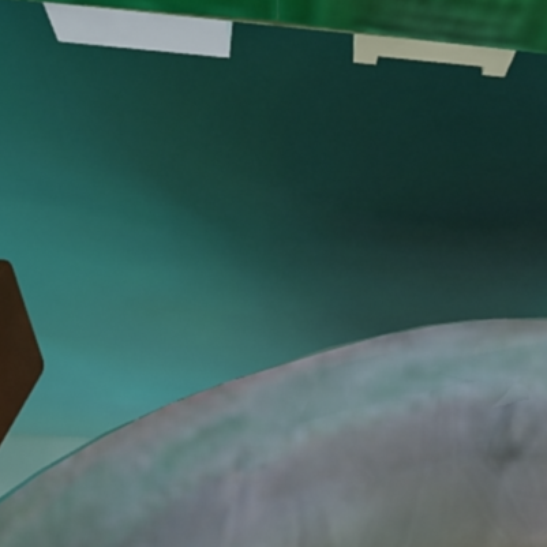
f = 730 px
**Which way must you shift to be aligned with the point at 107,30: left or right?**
left

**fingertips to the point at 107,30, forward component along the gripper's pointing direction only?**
about 21 millimetres

